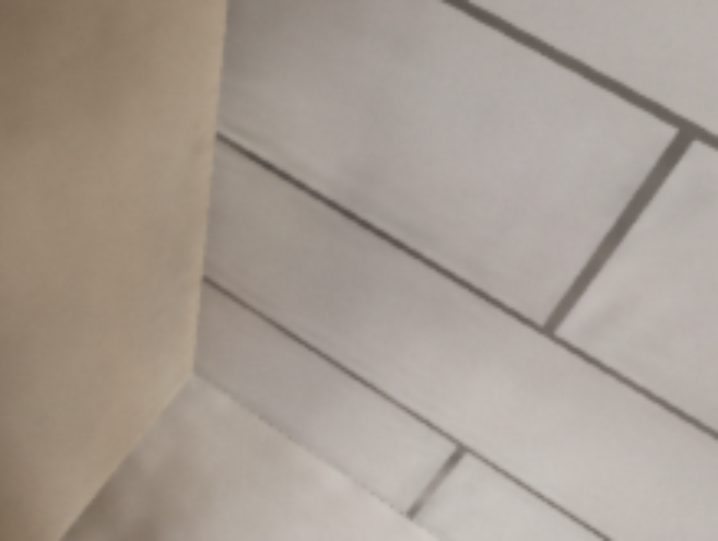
Which is farther from the spot the photo was taken from, the point at column 558, row 421 or the point at column 34, row 336? Use a full sentence.
Between the point at column 34, row 336 and the point at column 558, row 421, the one that lies farther from the camera is the point at column 558, row 421.
is the point at column 326, row 329 more distant from the lens than the point at column 565, row 336
True or false?
True
The point at column 109, row 532: less than 10 cm from camera? True or false?
False
Can you tell how far the point at column 11, row 427 is from the camera? Use centimetres. Use a full sentence.
The point at column 11, row 427 sits 12.8 cm from the camera.
Tell me the distance from the viewpoint to the point at column 329, row 375. Use centimetres. Use a full sentence.
The depth of the point at column 329, row 375 is 16.7 cm.
Give me the direct distance from the point at column 11, row 427 to the point at column 329, row 375. Use centimetres. Use a full sentence.
The point at column 329, row 375 lies at a distance from the point at column 11, row 427 of about 5.5 cm.
